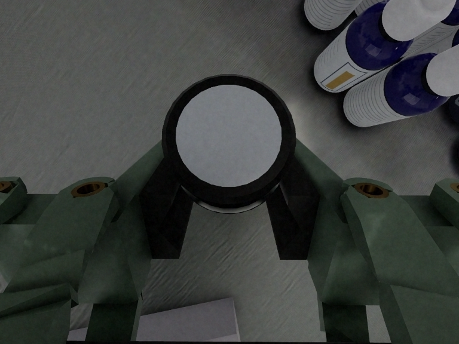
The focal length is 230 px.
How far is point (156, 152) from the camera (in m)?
0.07
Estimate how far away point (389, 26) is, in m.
0.11
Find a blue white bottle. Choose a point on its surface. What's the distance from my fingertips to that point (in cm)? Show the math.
Where the fingertips would meet: pixel (230, 156), depth ≈ 10.2 cm
Blue white bottle: pixel (401, 93), depth ≈ 12.2 cm
Forward = object depth − fingertip depth = 12.2 − 10.2 = 2.0 cm
Right of the fingertips ≈ 9.3 cm
Down from the fingertips ≈ -3.6 cm
Straight-line distance = √(forward² + right² + down²) = √(2.0² + 9.3² + (-3.6)²) = 10.2 cm
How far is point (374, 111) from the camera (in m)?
0.14
